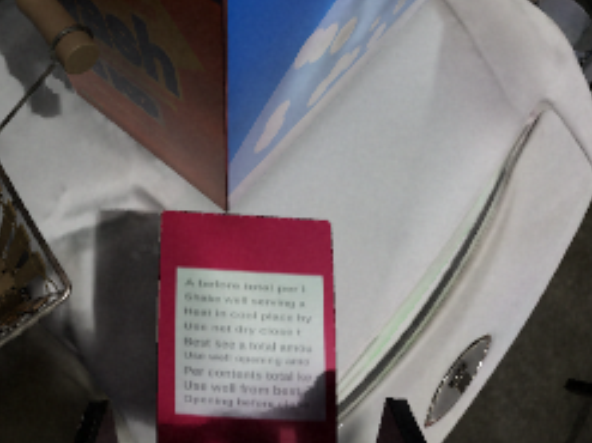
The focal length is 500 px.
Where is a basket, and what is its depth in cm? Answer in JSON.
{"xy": [73, 53], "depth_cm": 19.8}
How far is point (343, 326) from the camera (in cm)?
32.2
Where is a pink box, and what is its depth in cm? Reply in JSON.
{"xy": [284, 413], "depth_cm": 17.1}
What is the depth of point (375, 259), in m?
0.33
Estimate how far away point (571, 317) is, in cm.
121.9
